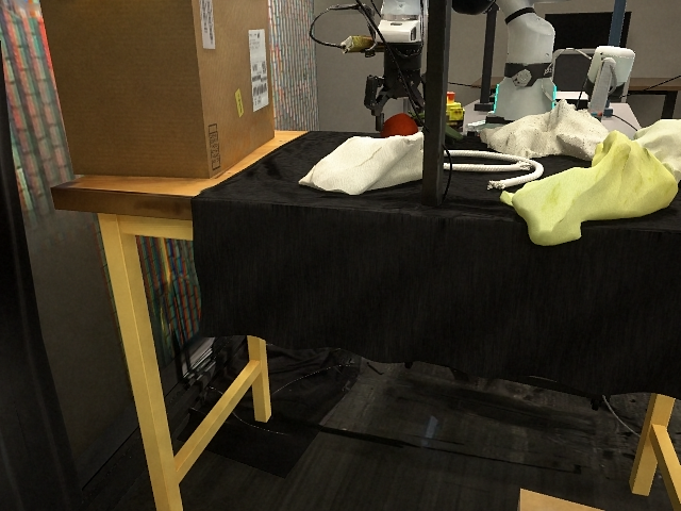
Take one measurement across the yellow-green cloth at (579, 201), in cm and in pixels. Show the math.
Actual span ~ 19.4 cm
Endpoints: (527, 230), (657, 159)
Span in the image = sqrt((657 - 527)**2 + (230 - 159)**2) = 148 px
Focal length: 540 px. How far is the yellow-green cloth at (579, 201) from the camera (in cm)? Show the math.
Depth = focal length * actual span / span in the image = 540 * 19.4 / 148 = 70.8 cm
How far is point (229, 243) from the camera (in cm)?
80.6
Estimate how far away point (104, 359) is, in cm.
137.8
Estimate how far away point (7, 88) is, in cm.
104.9
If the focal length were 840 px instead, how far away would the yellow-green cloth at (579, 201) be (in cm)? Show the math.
Depth = focal length * actual span / span in the image = 840 * 19.4 / 148 = 110.1 cm
